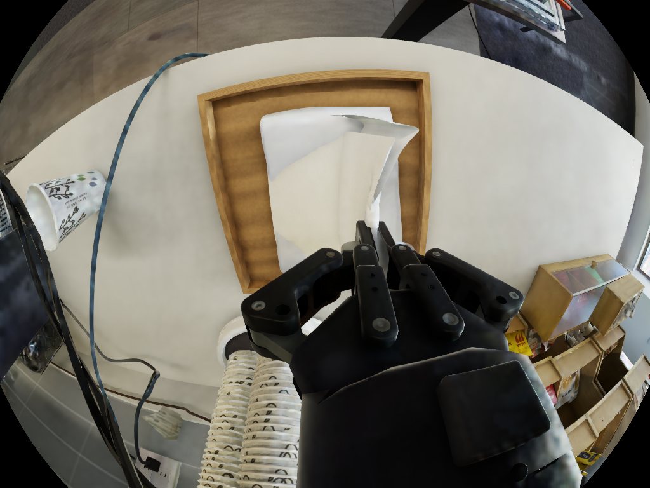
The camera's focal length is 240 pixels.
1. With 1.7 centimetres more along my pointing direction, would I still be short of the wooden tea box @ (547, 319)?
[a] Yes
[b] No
[a] Yes
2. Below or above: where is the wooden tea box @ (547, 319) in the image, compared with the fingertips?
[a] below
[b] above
[a] below
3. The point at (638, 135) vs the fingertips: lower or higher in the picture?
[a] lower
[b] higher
[b] higher
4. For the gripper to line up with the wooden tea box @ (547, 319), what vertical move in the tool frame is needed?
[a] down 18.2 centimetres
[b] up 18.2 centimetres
[a] down 18.2 centimetres
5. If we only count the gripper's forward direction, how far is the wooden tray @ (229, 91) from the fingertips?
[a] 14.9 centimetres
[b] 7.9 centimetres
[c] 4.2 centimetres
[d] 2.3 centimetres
[b] 7.9 centimetres
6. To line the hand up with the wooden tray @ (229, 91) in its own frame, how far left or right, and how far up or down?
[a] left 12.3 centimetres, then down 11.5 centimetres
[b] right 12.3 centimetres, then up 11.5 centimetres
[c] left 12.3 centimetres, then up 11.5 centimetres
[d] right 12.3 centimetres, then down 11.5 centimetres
[c] left 12.3 centimetres, then up 11.5 centimetres
